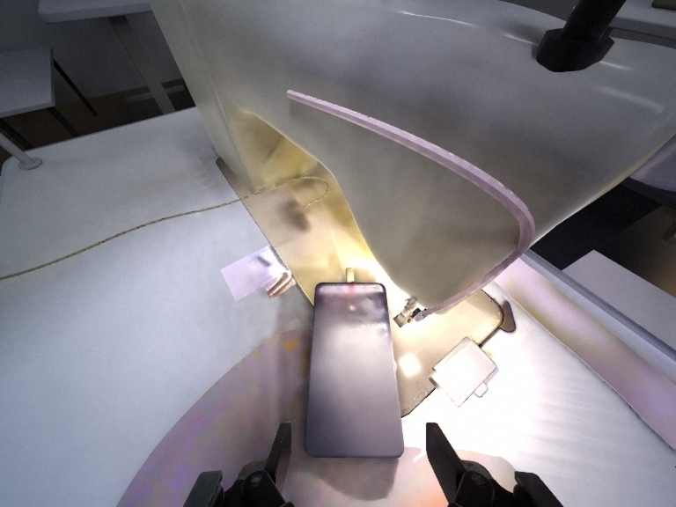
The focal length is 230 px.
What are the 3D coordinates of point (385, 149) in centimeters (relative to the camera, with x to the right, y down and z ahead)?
(2.3, -5.1, 11.3)

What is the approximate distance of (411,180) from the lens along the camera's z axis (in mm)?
112

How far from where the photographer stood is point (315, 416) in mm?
191

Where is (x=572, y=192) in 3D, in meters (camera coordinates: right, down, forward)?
(0.069, -0.018, 0.068)

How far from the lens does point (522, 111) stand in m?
0.069

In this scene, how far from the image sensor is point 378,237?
0.162 metres

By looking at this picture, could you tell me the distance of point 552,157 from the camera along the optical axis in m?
0.067

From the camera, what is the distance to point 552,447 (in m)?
0.191

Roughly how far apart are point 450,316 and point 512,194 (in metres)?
0.218

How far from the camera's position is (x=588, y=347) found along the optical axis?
233 millimetres

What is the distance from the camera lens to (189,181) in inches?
15.04

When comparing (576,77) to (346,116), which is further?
(346,116)

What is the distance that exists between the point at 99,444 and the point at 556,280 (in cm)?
48.0

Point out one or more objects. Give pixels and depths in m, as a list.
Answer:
- pale fabric strip (620, 365): 0.224 m

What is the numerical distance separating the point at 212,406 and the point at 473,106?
0.268 meters

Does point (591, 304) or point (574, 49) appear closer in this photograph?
point (574, 49)

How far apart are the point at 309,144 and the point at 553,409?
0.984 ft

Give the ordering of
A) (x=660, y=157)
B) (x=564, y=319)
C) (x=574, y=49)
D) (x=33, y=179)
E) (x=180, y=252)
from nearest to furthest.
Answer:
(x=574, y=49) < (x=564, y=319) < (x=180, y=252) < (x=660, y=157) < (x=33, y=179)
